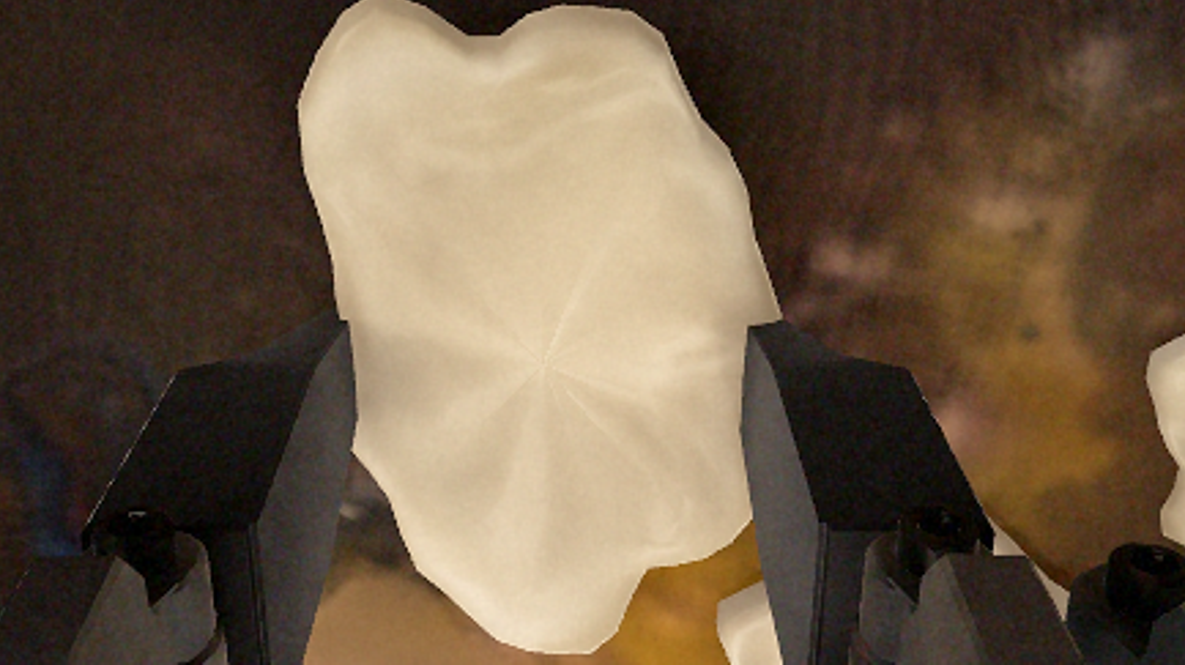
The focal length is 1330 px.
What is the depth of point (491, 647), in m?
0.19
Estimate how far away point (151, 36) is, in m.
0.15
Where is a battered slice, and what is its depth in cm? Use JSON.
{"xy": [458, 203], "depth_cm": 13.2}
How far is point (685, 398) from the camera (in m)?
0.14
